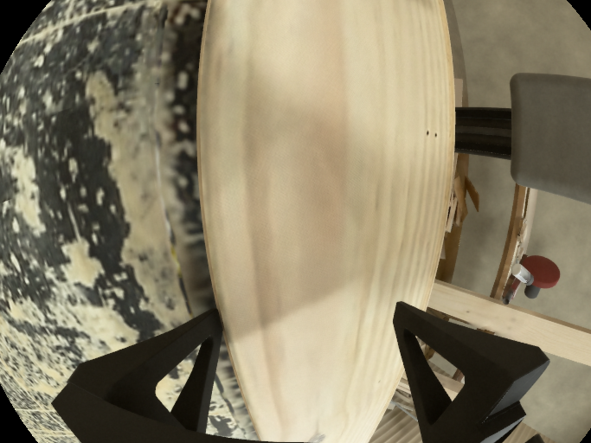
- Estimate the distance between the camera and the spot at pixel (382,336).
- ~17 cm
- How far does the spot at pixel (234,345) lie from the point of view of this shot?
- ~11 cm
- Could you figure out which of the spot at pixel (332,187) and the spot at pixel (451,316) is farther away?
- the spot at pixel (451,316)
